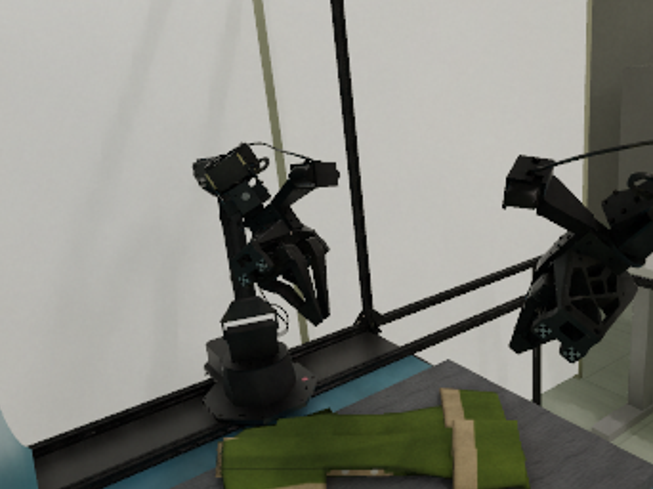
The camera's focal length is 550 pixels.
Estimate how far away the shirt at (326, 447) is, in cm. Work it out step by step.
Real span: about 38.7 cm
Endpoints: (217, 453), (519, 438)
Span in the image = sqrt((519 - 217)^2 + (453 - 438)^2) = 302 px
Depth = focal length * real span / span in the image = 550 * 38.7 / 302 = 70.5 cm
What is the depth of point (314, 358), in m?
1.213
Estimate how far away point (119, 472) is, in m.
0.878
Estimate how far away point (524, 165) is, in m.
0.478
